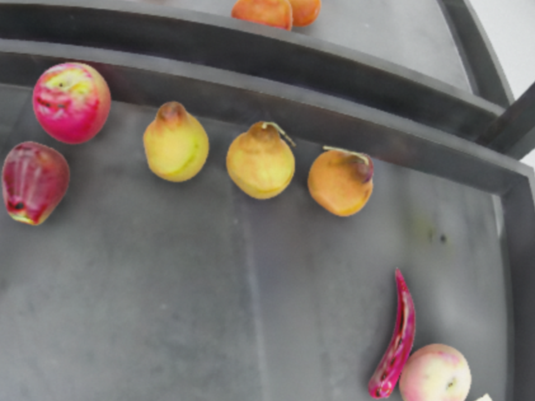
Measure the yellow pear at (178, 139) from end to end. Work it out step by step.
Physical size ≈ 7.6 cm
Edge pixels: (150, 169), (198, 120)
Apparent size = √((198 - 150)² + (169 - 120)²) = 69 px
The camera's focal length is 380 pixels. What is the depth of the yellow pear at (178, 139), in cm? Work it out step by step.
Distance = focal length · physical size / apparent size = 380 · 7.6 / 69 = 41.9 cm
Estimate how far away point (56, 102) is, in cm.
37.1
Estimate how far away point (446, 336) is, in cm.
39.0
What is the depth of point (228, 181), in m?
0.45
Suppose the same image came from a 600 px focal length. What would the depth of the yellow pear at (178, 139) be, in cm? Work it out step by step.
Distance = focal length · physical size / apparent size = 600 · 7.6 / 69 = 66.1 cm
